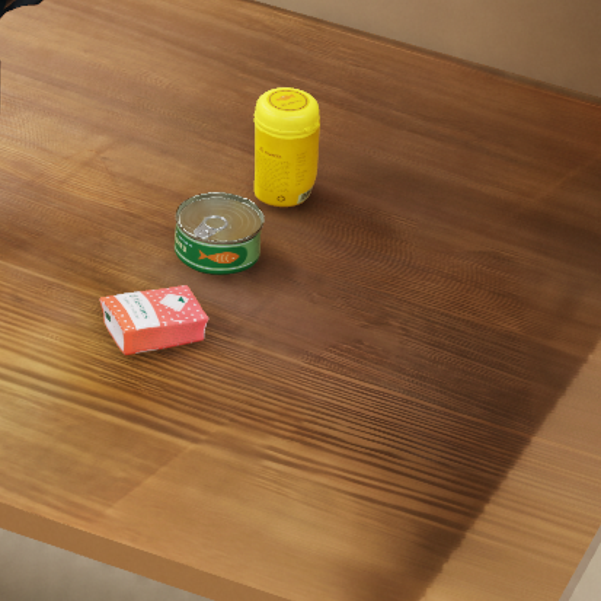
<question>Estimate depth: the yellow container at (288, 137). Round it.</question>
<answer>2.5 m</answer>
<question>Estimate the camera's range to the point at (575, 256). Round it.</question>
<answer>2.5 m</answer>
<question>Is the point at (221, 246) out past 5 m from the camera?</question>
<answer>No</answer>
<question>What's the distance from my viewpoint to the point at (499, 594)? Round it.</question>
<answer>2.2 m</answer>
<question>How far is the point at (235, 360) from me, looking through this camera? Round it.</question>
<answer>2.4 m</answer>
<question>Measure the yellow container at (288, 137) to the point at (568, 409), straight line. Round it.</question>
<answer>0.4 m</answer>
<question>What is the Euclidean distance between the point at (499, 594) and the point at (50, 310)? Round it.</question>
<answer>0.5 m</answer>
